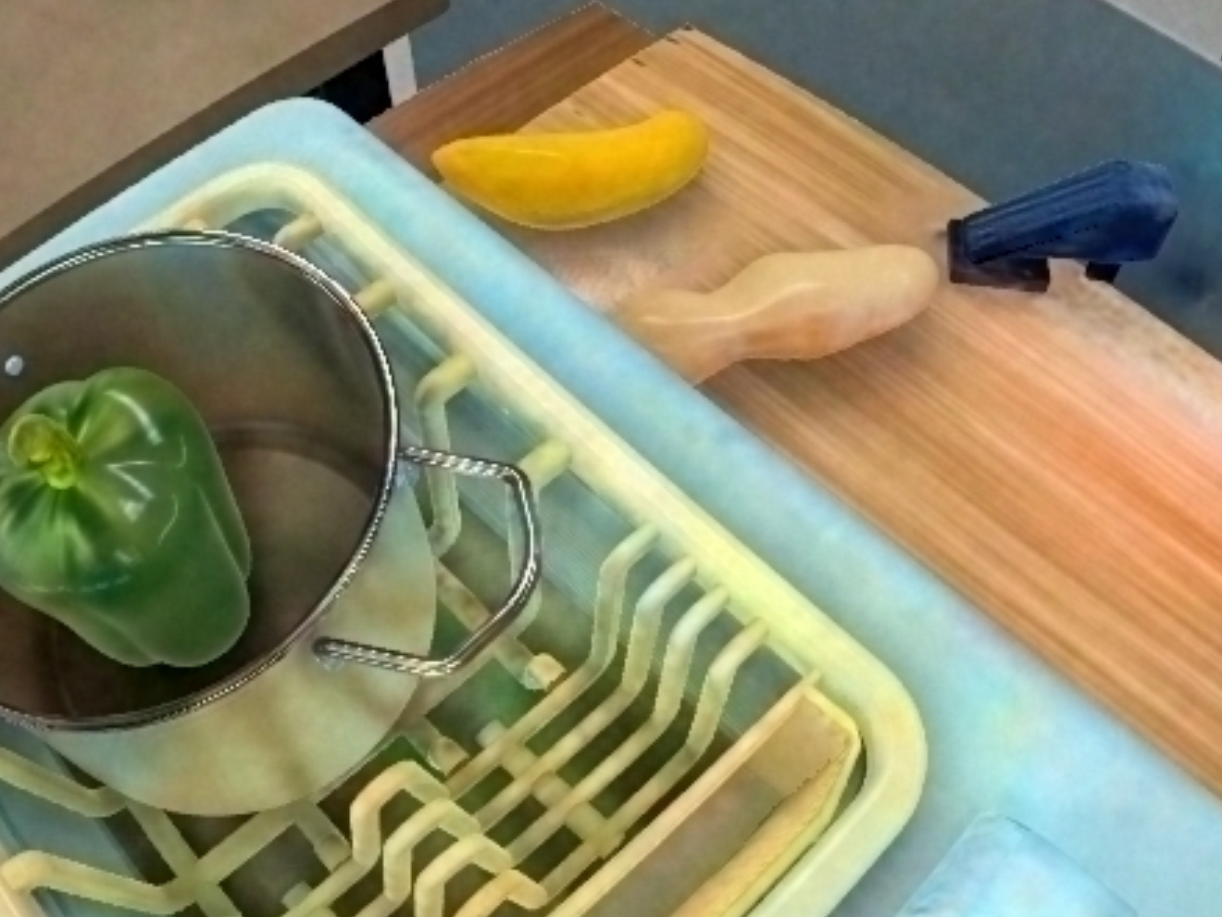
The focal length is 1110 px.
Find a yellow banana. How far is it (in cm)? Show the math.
Pixel: (515, 179)
Endpoints: (458, 191), (704, 158)
Apparent size = sqrt((704 - 458)^2 + (191 - 158)^2) = 248 px
Real size: about 7.6 cm
Distance = focal length * real size / apparent size = 1110 * 7.6 / 248 = 34.0 cm
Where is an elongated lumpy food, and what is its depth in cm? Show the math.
Pixel: (684, 326)
Endpoints: (764, 256), (787, 357)
Apparent size = sqrt((787 - 764)^2 + (357 - 256)^2) = 104 px
Real size: about 2.8 cm
Distance = focal length * real size / apparent size = 1110 * 2.8 / 104 = 29.9 cm
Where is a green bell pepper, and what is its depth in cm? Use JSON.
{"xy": [79, 507], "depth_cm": 16.4}
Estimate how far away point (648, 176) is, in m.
0.33
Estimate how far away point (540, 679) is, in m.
0.20
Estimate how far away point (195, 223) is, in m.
0.22
